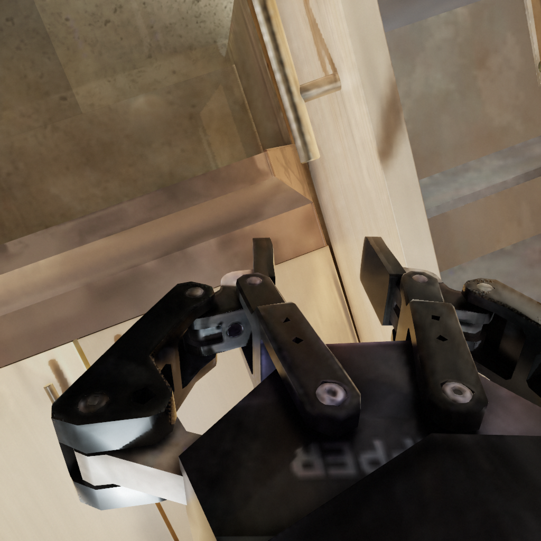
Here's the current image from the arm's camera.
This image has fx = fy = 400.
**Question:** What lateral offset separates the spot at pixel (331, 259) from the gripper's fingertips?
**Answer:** 9.2 centimeters right

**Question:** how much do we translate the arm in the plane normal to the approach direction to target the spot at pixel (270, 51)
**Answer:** 1.6 centimeters left / 8.2 centimeters up

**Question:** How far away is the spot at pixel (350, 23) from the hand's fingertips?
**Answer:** approx. 10.5 centimeters

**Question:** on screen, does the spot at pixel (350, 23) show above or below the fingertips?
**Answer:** above

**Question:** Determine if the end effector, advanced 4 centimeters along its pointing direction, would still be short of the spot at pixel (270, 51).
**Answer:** yes

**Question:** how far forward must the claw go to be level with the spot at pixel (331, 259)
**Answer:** approx. 38.4 centimeters

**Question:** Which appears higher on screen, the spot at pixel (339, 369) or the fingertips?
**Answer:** the fingertips

